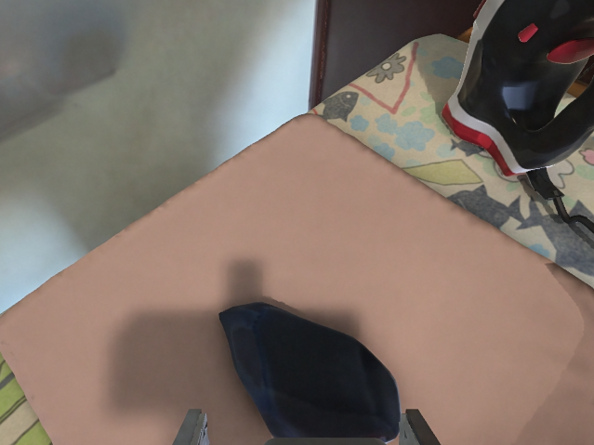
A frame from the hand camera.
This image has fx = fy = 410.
From the camera, how far is the small dark navy cloth at (311, 392), in cm?
26.5
please estimate depth for point (481, 429)
[cm]
28.8
What is the distance between the camera and point (146, 337), in cm?
31.3
Tell me which of point (154, 292) and point (572, 188) sits nearer to the lens.
point (154, 292)
